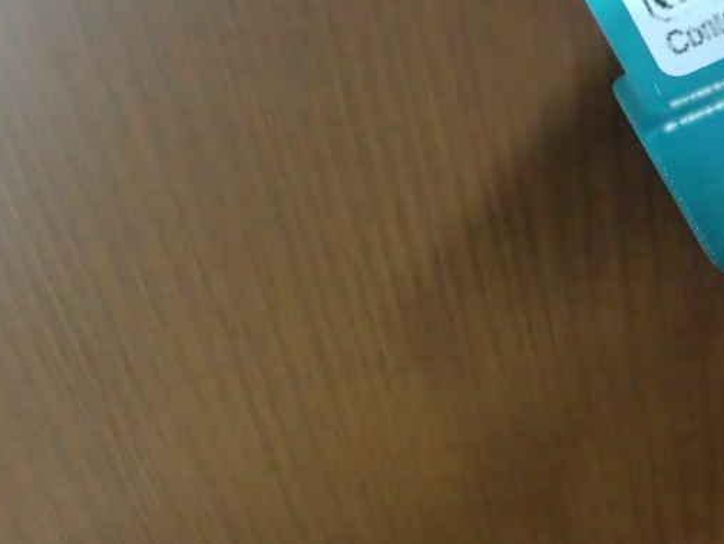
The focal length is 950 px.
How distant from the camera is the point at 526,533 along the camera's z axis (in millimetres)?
215

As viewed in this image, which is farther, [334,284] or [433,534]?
[433,534]

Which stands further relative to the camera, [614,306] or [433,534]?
[433,534]

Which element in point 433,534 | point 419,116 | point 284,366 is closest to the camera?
point 419,116

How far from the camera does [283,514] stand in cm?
21.4

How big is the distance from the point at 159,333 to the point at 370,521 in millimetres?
66

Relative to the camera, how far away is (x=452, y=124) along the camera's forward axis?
0.166 m

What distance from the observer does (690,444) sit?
0.661ft

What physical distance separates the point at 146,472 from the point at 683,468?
0.117 meters

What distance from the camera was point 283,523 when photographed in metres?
0.215

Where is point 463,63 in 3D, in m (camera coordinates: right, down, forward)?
(0.017, -0.035, 0.161)

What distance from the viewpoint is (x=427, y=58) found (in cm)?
16.1

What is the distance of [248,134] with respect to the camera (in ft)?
0.552

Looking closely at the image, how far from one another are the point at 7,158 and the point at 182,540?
9.7 centimetres

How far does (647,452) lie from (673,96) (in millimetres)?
96

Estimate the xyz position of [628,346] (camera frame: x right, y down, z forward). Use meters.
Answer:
(0.053, 0.015, 0.189)

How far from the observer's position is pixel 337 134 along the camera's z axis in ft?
0.551

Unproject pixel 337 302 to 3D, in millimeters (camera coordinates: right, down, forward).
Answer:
(-5, 6, 185)

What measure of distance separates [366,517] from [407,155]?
0.088 meters

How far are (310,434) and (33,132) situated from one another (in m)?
0.082

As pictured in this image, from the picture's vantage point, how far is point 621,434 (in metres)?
0.200

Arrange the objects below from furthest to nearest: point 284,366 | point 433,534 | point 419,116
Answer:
point 433,534, point 284,366, point 419,116
